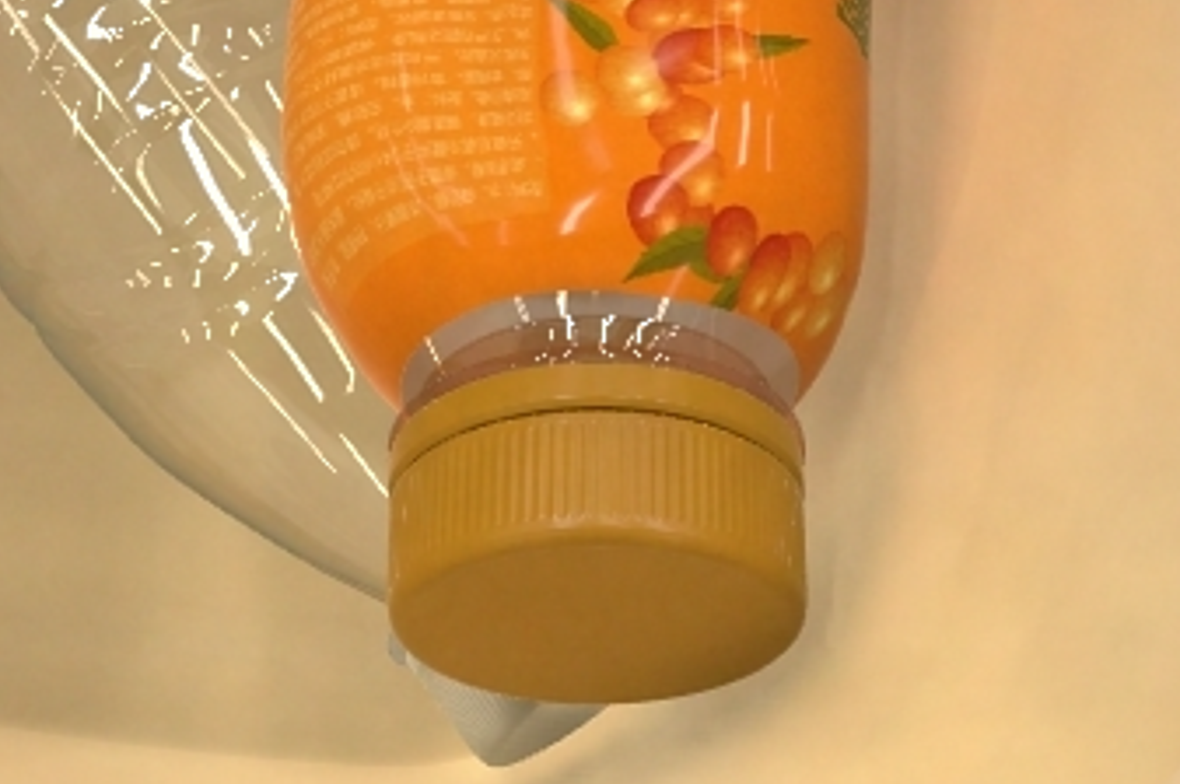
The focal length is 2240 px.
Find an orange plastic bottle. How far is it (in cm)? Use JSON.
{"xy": [674, 190], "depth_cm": 21.1}
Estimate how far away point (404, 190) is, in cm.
21.7
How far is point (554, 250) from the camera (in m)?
0.21
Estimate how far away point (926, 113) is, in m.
0.23
